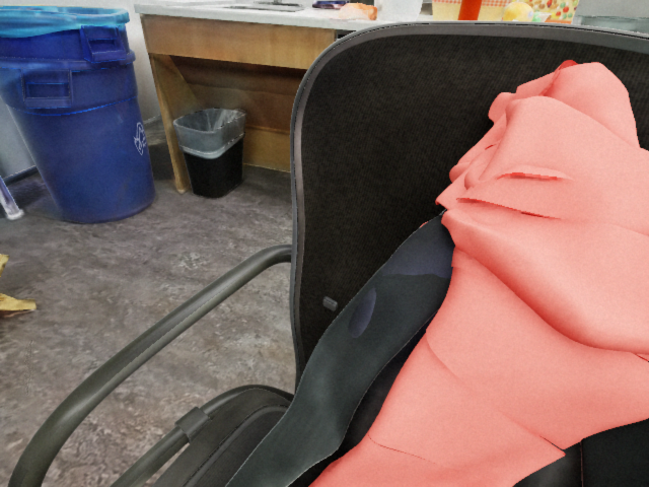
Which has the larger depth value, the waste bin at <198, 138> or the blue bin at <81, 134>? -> the waste bin
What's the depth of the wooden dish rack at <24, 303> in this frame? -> 1262 mm
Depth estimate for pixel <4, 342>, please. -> 1184 mm
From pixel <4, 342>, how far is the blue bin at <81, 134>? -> 819 mm
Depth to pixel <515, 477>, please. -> 259 mm
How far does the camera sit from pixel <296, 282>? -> 503 mm
